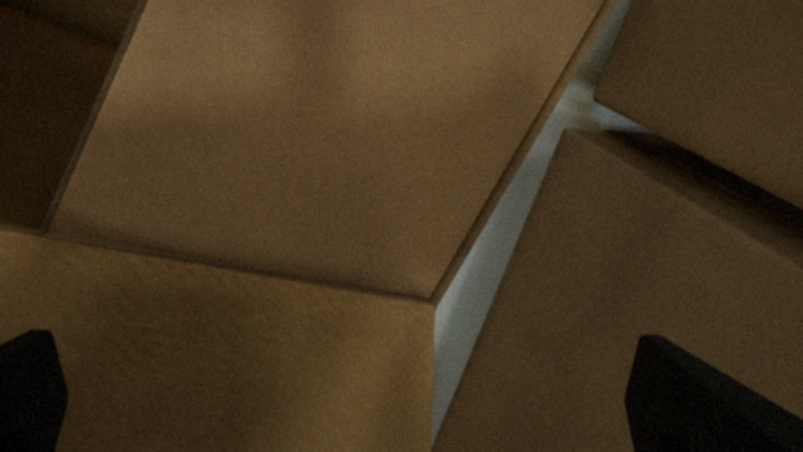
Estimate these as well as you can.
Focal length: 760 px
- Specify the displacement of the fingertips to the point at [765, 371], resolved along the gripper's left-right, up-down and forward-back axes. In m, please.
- right: 0.209 meters, then down: 0.199 meters, then forward: 0.212 meters
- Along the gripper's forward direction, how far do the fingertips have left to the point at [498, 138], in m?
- 0.155 meters
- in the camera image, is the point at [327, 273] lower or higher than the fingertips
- higher
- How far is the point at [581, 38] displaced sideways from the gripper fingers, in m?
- right: 0.076 meters
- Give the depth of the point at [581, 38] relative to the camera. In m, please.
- 0.268 meters
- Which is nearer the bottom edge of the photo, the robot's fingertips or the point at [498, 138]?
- the robot's fingertips
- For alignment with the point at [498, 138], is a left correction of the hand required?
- no
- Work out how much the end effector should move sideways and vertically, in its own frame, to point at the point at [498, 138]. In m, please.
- right: 0.047 meters, then down: 0.035 meters
